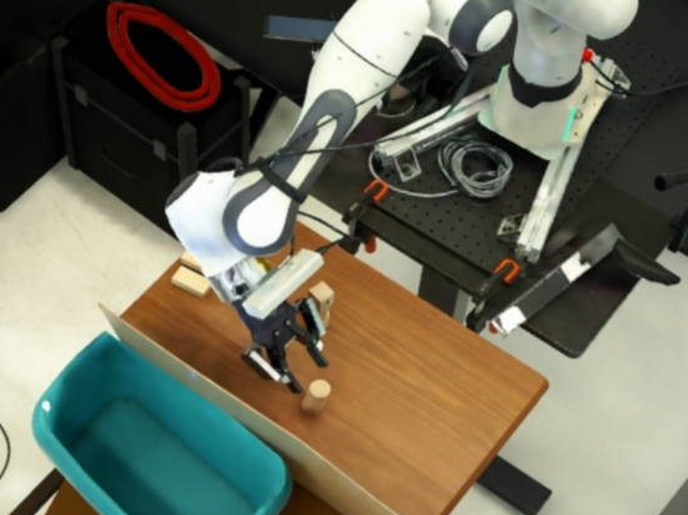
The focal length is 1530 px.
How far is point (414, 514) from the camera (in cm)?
224.1
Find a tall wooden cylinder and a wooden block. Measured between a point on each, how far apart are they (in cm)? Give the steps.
Tall wooden cylinder: at (312, 400), depth ≈ 229.4 cm
Wooden block: at (191, 279), depth ≈ 245.0 cm
Offset in the image plane ≈ 26.1 cm
Depth offset = 245.0 − 229.4 = 15.6 cm
Total distance = √(offset in the image plane² + depth offset²) = √(26.1² + 15.6²) = 30.4 cm
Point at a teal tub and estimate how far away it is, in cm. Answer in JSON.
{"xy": [179, 498], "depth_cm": 239.2}
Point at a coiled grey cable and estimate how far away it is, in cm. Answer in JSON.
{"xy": [452, 174], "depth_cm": 261.6}
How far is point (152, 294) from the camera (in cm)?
244.9
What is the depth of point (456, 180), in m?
2.61
